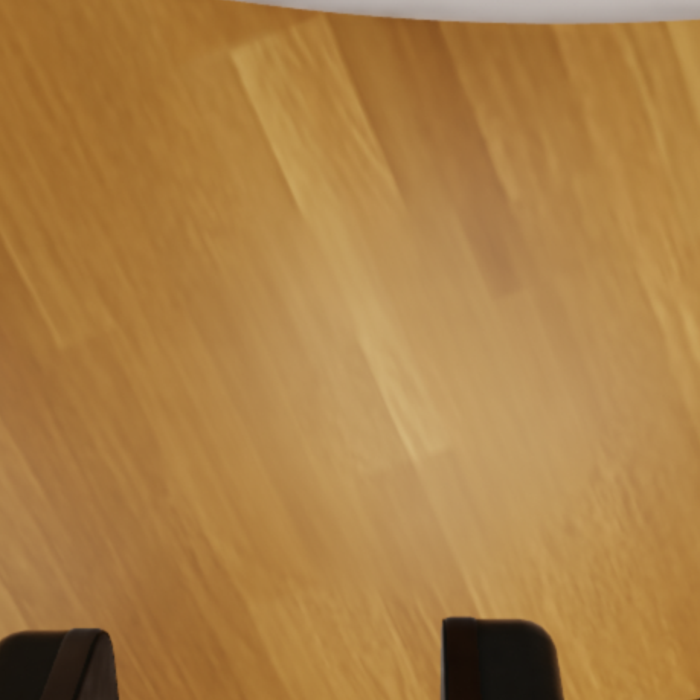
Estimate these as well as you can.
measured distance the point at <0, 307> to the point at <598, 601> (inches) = 8
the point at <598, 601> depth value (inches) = 17
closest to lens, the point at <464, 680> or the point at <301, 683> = point at <464, 680>
